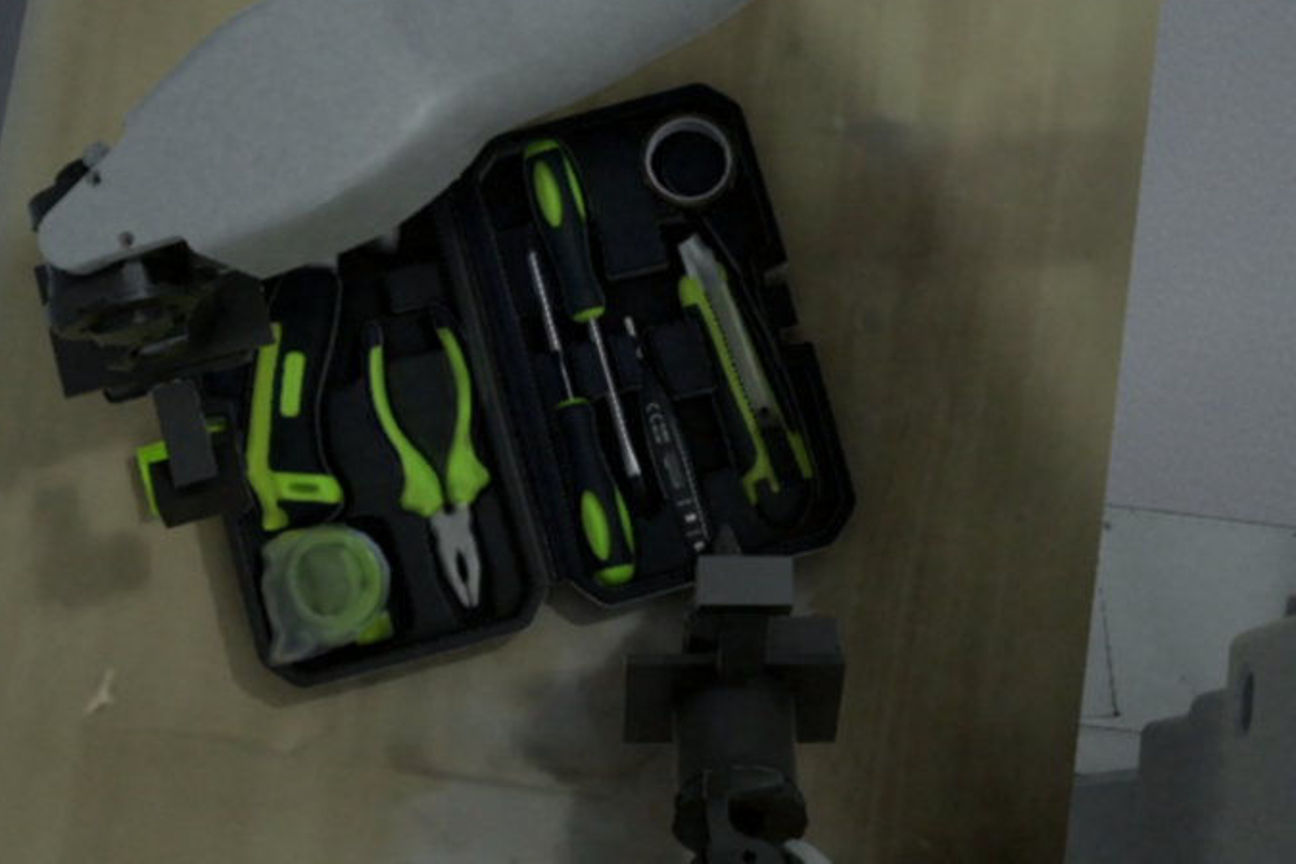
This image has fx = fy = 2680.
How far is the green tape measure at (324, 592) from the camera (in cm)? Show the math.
Actual span ≈ 6.3 cm
Edge pixels: (263, 597), (389, 587)
Apparent span = sqrt((389 - 263)^2 + (597 - 587)^2) = 126 px
Depth = focal length * actual span / apparent span = 2680 * 6.3 / 126 = 134.0 cm
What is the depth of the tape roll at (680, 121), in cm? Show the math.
Actual span ≈ 5.3 cm
Edge pixels: (653, 125), (725, 197)
Apparent span = sqrt((725 - 653)^2 + (197 - 125)^2) = 102 px
Depth = focal length * actual span / apparent span = 2680 * 5.3 / 102 = 139.3 cm
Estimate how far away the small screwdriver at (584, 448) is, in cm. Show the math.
Actual span ≈ 18.6 cm
Edge pixels: (531, 234), (618, 583)
Apparent span = sqrt((618 - 531)^2 + (583 - 234)^2) = 360 px
Depth = focal length * actual span / apparent span = 2680 * 18.6 / 360 = 138.5 cm
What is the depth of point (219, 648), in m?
1.363
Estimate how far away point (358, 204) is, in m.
1.110
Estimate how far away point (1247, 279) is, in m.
2.160
